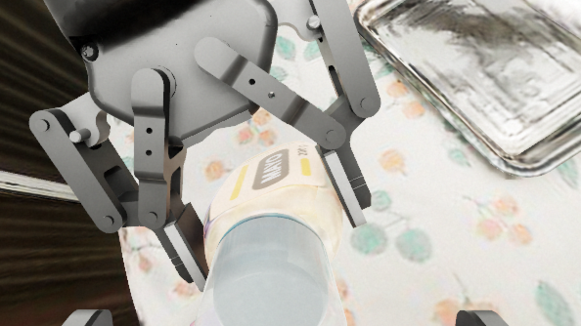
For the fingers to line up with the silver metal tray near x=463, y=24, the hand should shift 21.3 cm right.
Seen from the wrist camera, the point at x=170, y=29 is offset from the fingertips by 4.3 cm left.
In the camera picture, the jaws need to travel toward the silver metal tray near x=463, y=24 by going up.
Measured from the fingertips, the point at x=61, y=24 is 11.8 cm away.
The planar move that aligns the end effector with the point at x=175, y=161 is 4.7 cm left and 2.5 cm up.
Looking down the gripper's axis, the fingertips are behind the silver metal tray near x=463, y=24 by 28.9 cm.
